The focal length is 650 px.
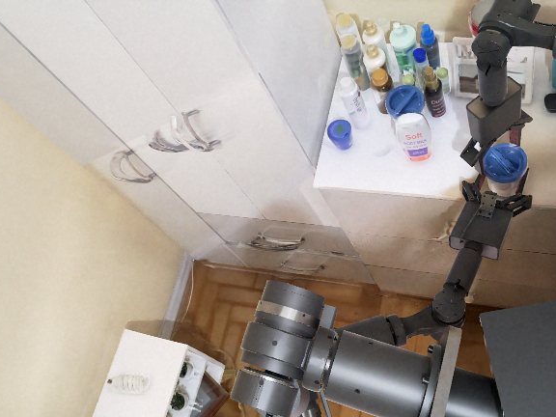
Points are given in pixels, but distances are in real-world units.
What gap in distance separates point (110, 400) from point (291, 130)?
1.125m

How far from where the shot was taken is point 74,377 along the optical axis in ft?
6.894

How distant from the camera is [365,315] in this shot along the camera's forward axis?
7.867 ft

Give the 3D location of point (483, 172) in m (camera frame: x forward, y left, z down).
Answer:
(1.340, -0.416, -0.073)

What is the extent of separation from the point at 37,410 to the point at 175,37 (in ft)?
4.319

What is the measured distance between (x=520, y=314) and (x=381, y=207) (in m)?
0.841

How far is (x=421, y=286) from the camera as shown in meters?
2.126

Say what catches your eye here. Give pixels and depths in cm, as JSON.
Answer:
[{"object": "wardrobe drawer", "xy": [352, 263], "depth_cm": 215.2}, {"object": "wardrobe door", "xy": [184, 165], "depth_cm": 175.1}, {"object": "white lotion bottle", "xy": [421, 135], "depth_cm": 140.3}]

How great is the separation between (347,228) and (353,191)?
255 millimetres

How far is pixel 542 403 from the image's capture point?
71.6 cm

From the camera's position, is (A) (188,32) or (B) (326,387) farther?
(A) (188,32)

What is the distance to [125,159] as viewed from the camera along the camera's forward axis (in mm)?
1766

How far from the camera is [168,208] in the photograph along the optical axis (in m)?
2.113

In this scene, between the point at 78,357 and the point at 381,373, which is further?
the point at 78,357

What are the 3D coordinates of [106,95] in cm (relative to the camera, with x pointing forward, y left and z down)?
(147.6, 39.3, -26.0)

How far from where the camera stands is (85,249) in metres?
2.093

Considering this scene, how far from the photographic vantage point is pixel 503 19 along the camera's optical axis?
1.027m
